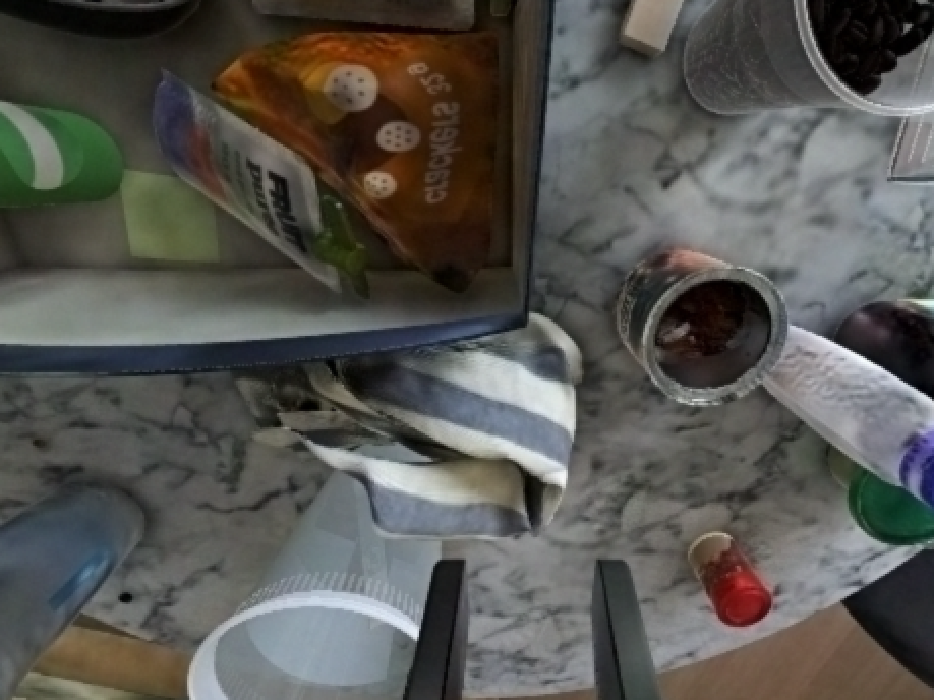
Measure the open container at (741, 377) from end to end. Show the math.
True size ≈ 8.6 cm
Edge pixels: (673, 400), (720, 260)
Size in pixels = √((720 − 673)² + (400 − 260)²) = 148 px
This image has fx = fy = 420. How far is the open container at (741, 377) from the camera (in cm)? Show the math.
Distance from the camera = focal length × true size ÷ size in pixels = 420 × 8.6 ÷ 148 = 24.4 cm
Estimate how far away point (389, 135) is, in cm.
18.1
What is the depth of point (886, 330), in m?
0.266
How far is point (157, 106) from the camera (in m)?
0.199
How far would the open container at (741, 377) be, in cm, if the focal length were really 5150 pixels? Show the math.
Distance from the camera = focal length × true size ÷ size in pixels = 5150 × 8.6 ÷ 148 = 299.3 cm
